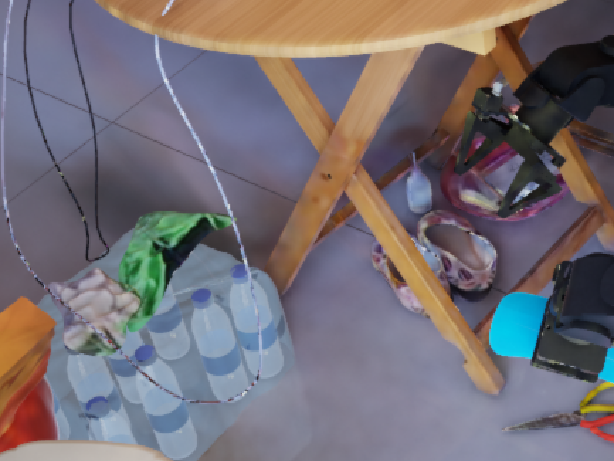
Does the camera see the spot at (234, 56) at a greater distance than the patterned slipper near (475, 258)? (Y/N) Y.
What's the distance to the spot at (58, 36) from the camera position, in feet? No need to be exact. 9 ft.
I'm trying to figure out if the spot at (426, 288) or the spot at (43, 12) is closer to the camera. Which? The spot at (426, 288).
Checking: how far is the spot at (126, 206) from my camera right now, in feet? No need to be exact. 7 ft.
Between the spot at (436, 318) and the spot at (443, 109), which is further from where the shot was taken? The spot at (443, 109).
